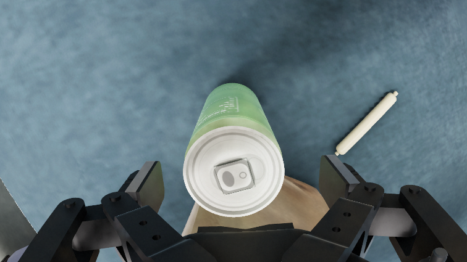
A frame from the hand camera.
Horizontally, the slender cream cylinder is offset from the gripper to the right.
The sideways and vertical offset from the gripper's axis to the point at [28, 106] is 251 millimetres to the left and 17 millimetres up.
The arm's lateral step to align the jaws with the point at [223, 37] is 12 millimetres to the left.
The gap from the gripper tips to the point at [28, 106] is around 286 millimetres.
